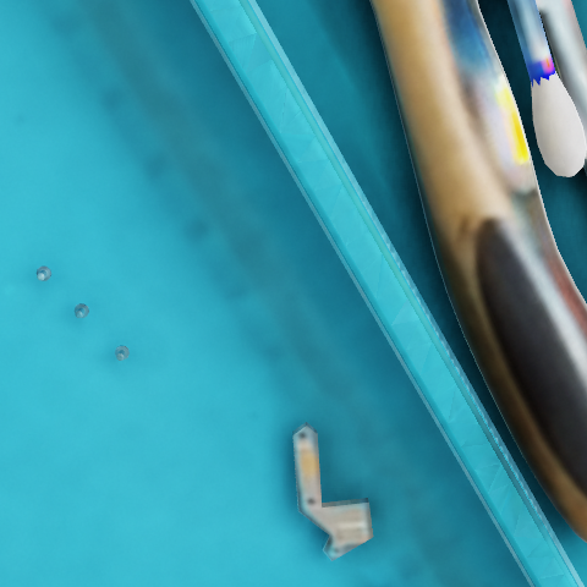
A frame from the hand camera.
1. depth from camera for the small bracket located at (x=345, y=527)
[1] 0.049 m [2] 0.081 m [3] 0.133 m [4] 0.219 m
3
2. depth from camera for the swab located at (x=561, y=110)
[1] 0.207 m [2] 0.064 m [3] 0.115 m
3
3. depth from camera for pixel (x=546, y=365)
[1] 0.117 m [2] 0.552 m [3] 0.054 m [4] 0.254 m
1
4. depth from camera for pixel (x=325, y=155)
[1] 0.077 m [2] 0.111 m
2
